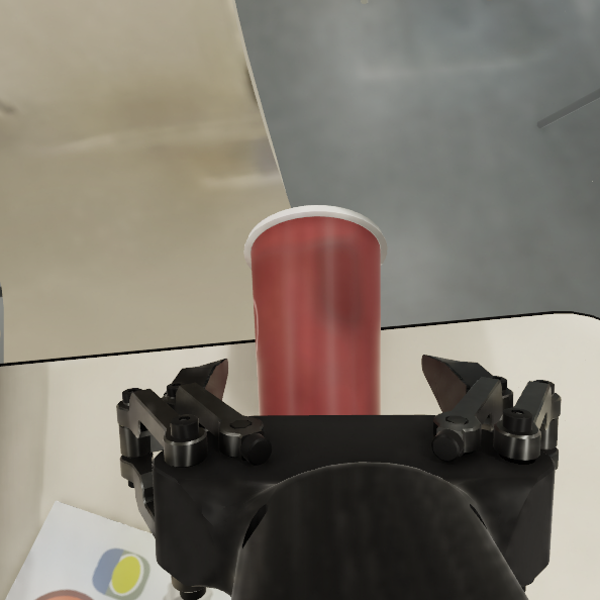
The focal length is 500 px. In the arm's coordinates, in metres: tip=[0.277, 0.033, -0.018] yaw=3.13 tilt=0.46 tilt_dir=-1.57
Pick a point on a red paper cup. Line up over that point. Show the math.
Red paper cup: pixel (300, 303)
Going straight down, the gripper lands at: (322, 365)
Gap right in the picture ~ -0.010 m
Gap up in the picture ~ 0.033 m
Picture right, in the arm's axes = (cos(yaw), sin(yaw)) = (cos(3.13), sin(3.13)) = (-1.000, 0.012)
Picture up, in the arm's axes = (-sin(yaw), cos(yaw)) = (-0.012, -1.000)
Move = gap right * picture right + gap up * picture up = -0.010 * (-1.000, 0.012) + 0.033 * (-0.012, -1.000) = (0.010, -0.033) m
Target = tip + move = (0.277, 0.033) + (0.010, -0.033) = (0.287, 0.000) m
Length of the move = sqrt(0.010**2 + (-0.033)**2) = 0.034 m
Lined up before moving (within 0.02 m)? 0.034 >= 0.02, so no
